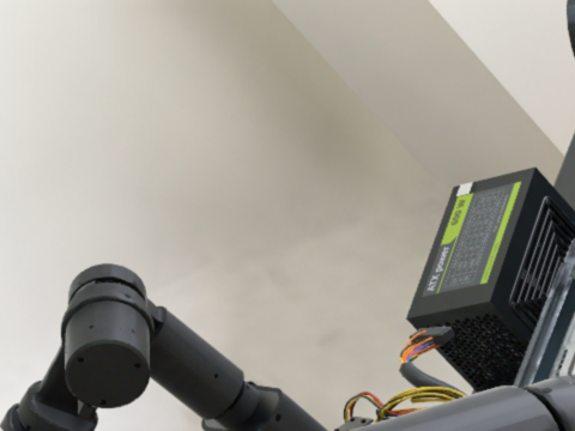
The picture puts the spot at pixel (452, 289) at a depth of 2.32 metres.
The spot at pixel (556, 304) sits 2.19 metres from the camera.
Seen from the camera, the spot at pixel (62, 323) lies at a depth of 1.99 metres.
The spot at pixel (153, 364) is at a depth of 2.03 metres.
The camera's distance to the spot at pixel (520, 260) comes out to 2.32 metres.
